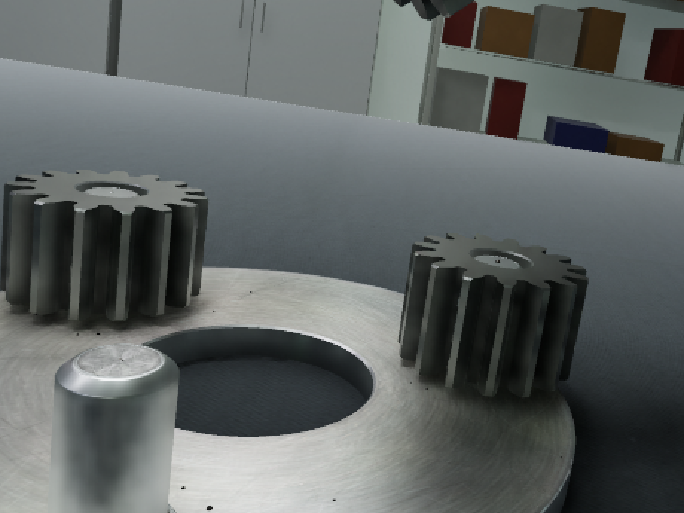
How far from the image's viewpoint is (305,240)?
29.3 cm

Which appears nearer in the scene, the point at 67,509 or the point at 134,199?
the point at 67,509

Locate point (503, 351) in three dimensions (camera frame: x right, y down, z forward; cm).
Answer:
(3.5, 2.1, 15.6)

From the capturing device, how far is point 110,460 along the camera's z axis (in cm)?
10.2

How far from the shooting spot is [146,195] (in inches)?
7.38

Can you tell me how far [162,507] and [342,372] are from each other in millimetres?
75

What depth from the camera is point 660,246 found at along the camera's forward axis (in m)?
0.36

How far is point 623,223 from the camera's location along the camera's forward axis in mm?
400

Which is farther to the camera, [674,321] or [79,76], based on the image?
[79,76]

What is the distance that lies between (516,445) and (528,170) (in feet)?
1.43

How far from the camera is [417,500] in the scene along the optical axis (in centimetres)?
12.3

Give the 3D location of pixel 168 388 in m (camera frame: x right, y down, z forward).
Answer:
(-0.021, 0.017, 0.104)

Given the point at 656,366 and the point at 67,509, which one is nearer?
the point at 67,509

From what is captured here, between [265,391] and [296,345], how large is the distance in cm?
1.8

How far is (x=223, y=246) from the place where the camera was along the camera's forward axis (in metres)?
0.27

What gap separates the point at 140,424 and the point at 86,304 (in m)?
0.08

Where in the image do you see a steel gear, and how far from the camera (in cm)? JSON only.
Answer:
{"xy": [458, 305], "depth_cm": 15.5}

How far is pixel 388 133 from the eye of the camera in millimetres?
649
